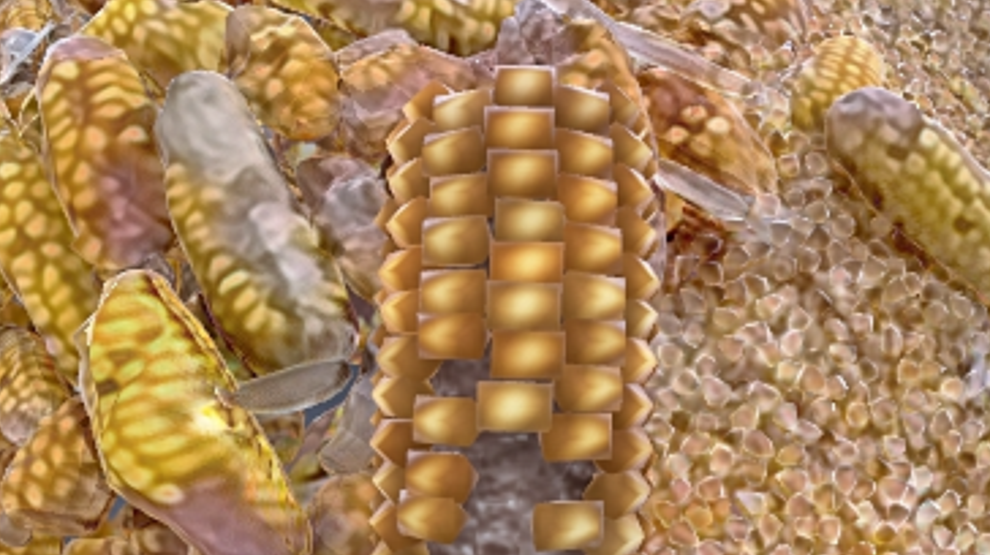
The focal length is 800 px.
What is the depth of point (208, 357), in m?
0.166
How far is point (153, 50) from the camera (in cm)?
19.7
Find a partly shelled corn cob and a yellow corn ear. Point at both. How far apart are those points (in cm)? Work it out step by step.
Partly shelled corn cob: at (528, 341), depth ≈ 8.9 cm
Yellow corn ear: at (221, 499), depth ≈ 15.9 cm
Gap in the image plane ≈ 7.2 cm
Depth gap = 15.9 − 8.9 = 7.0 cm
Straight-line distance = √(gap in the image plane² + depth gap²) = √(7.2² + 7.0²) = 10.0 cm
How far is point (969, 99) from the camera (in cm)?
28.6
